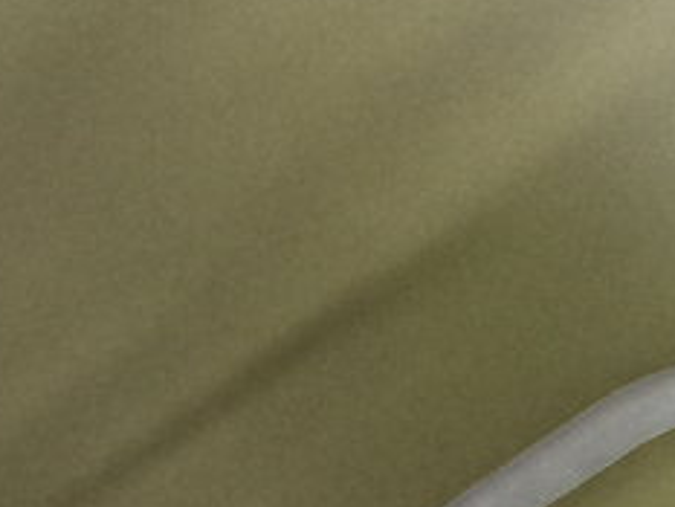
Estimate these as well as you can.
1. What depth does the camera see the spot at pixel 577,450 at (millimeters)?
109mm
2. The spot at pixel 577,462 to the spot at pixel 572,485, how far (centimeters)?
0.3cm
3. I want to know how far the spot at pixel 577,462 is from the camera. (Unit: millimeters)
109mm
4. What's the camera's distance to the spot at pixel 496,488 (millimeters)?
112mm
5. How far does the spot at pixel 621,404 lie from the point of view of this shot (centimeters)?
10.8cm
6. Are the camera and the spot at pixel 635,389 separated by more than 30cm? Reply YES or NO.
NO
